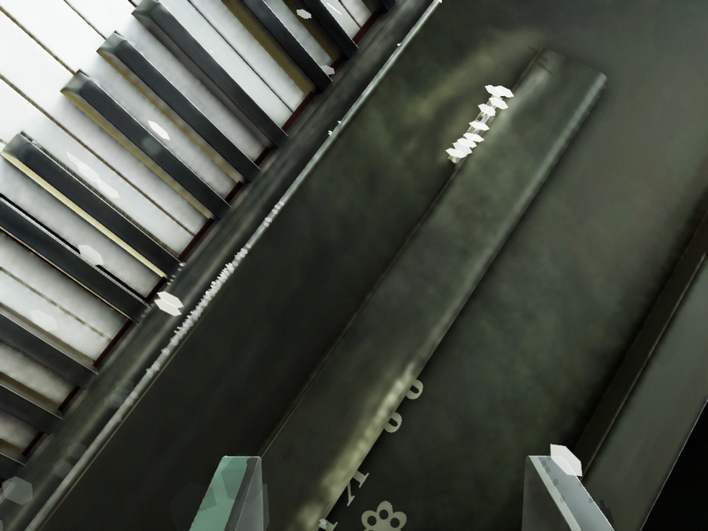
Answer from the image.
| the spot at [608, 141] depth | 29.6 centimetres |
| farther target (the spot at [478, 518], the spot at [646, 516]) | the spot at [478, 518] |
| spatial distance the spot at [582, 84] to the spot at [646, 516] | 19.1 centimetres |
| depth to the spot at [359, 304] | 27.5 centimetres |
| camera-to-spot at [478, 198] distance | 28.2 centimetres |
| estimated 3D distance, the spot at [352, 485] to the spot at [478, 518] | 5.0 centimetres |
